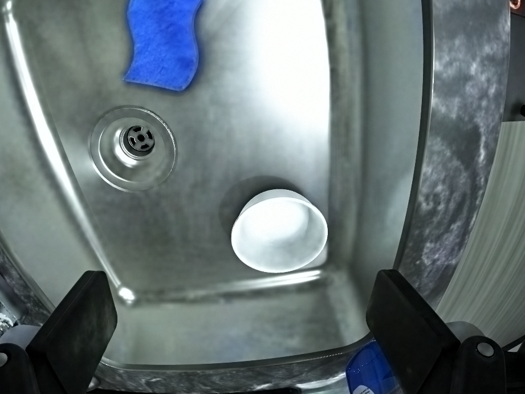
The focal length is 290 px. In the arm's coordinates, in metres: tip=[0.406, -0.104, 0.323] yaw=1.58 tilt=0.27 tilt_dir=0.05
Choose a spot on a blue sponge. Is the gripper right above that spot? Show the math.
Blue sponge: at (153, 31)
Where the gripper would land: (233, 102)
Error right in the picture ≈ -0.079 m
Error up in the picture ≈ 0.083 m
Picture right, in the arm's axes = (cos(yaw), sin(yaw)) = (cos(1.58), sin(1.58)) = (-0.009, 1.000)
Picture up, in the arm's axes = (-sin(yaw), cos(yaw)) = (-1.000, -0.009)
Move = error right * picture right + error up * picture up = -0.079 * (-0.009, 1.000) + 0.083 * (-1.000, -0.009) = (-0.082, -0.080) m
New position = tip + move = (0.406, -0.104) + (-0.082, -0.080) = (0.324, -0.184) m
Length of the move = sqrt((-0.082)^2 + (-0.080)^2) = 0.115 m
Lined up (within 0.02 m)? 0.115 >= 0.02, so no
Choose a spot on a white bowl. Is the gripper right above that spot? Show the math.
White bowl: at (285, 215)
Where the gripper would land: (233, 102)
Error right in the picture ≈ 0.068 m
Error up in the picture ≈ -0.145 m
Picture right, in the arm's axes = (cos(yaw), sin(yaw)) = (cos(1.58), sin(1.58)) = (-0.009, 1.000)
Picture up, in the arm's axes = (-sin(yaw), cos(yaw)) = (-1.000, -0.009)
Move = error right * picture right + error up * picture up = 0.068 * (-0.009, 1.000) + (-0.145) * (-1.000, -0.009) = (0.144, 0.069) m
New position = tip + move = (0.406, -0.104) + (0.144, 0.069) = (0.550, -0.035) m
Length of the move = sqrt(0.144^2 + 0.069^2) = 0.160 m
Lined up (within 0.02 m)? 0.160 >= 0.02, so no
